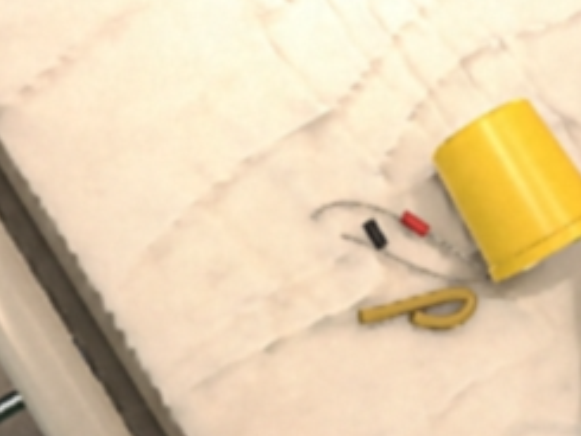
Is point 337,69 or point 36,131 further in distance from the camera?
point 337,69

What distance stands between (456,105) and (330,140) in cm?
15.4

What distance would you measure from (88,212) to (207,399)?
0.653 ft

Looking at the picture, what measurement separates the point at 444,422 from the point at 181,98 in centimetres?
40.0

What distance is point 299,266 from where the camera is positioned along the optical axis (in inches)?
29.70

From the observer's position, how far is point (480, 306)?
0.78m

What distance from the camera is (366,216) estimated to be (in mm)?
773

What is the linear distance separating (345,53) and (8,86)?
33.2cm

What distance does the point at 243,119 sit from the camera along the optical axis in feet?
2.52

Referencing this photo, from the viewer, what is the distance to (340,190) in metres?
0.78

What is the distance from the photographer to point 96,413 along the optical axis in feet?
1.60

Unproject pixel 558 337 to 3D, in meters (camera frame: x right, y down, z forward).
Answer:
(0.276, 0.123, 0.795)

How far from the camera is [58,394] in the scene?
0.48m

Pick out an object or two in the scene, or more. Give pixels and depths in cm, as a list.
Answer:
- mustard brown bent rod [439,323]: 75.0 cm
- yellow tub [489,171]: 70.7 cm

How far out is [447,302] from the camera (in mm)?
762

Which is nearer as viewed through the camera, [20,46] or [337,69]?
[20,46]

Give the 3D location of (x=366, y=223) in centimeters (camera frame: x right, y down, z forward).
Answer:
(7.4, 0.6, 75.8)
